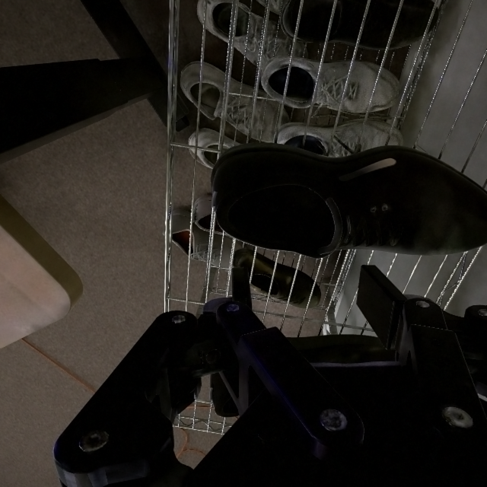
side offset from the fingertips to the surface at (32, 100) = left: 27.6 centimeters
shift to point the fingers at the wire shoe rack @ (173, 36) = left: 9.3 centimeters, up: 16.2 centimeters
forward TCP travel left to the wire shoe rack @ (173, 36) = 25.1 centimeters
the black shoe @ (441, 208) forward offset from the gripper tips along the gripper's axis = 17.1 centimeters
